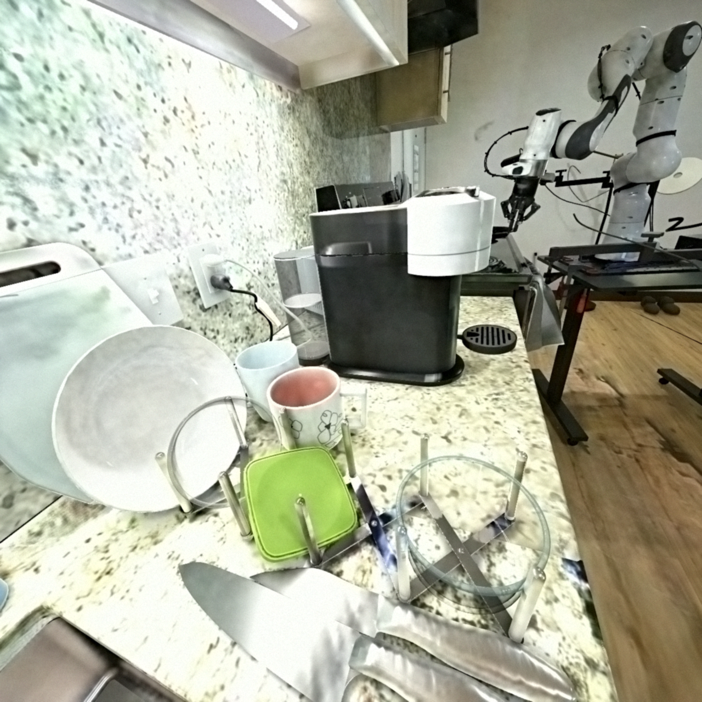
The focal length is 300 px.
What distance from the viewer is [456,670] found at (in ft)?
0.703

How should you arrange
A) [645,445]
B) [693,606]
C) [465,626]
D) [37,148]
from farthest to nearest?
[645,445] → [693,606] → [37,148] → [465,626]

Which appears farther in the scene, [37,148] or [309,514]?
[37,148]

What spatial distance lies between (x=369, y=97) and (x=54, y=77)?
4.323 ft

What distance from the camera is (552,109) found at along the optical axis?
2.981 feet

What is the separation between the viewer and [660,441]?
4.652ft

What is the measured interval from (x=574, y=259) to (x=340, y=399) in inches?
61.46

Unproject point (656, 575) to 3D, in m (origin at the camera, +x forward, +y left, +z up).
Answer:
(0.965, -0.982, -0.721)

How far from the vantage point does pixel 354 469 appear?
36.3 centimetres

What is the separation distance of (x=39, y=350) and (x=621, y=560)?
159.5 cm

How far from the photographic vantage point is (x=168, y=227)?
0.514 meters

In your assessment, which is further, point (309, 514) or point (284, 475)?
point (284, 475)

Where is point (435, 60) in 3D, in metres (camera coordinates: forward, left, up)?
(1.275, -0.359, 1.231)

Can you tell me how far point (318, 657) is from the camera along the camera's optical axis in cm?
23.2

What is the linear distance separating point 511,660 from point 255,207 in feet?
2.686

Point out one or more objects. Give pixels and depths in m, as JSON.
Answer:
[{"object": "steel knife", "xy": [286, 626], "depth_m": 0.251}, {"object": "coffee maker", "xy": [391, 327], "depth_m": 0.521}, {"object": "kitchen knife", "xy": [497, 665], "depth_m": 0.210}, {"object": "dish rack", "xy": [400, 567], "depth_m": 0.236}]

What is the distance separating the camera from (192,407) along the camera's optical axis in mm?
428

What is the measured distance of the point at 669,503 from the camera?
1163 millimetres
